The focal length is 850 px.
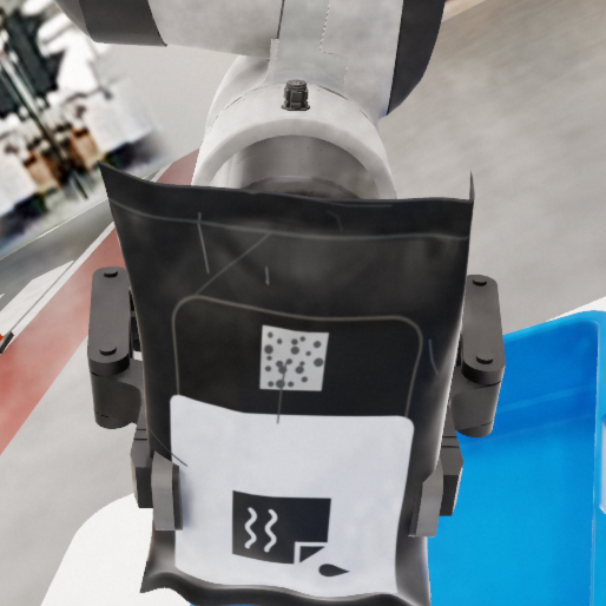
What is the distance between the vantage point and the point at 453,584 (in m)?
0.495

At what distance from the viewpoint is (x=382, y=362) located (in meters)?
0.184

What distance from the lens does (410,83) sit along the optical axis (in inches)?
15.82

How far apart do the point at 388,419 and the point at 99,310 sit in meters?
0.113

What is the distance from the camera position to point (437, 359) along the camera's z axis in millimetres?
184

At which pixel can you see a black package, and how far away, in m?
(311,298), 0.178 m

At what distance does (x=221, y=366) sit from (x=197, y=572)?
82 mm

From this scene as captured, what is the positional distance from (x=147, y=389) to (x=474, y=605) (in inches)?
13.30

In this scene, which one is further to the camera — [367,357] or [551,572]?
[551,572]

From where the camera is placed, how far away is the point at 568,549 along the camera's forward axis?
47.5 centimetres

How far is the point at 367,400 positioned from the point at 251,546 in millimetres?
54

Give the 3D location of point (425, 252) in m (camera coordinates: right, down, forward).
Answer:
(0.025, -0.010, 0.178)

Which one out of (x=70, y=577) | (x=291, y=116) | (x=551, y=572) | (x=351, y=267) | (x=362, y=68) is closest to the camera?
(x=351, y=267)

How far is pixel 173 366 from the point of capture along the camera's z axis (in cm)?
18.9

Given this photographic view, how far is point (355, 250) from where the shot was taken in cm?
17.8

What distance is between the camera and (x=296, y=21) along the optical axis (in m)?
0.371

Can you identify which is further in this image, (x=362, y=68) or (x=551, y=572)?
(x=551, y=572)

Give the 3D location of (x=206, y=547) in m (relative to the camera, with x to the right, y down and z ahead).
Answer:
(-0.025, 0.064, 0.218)
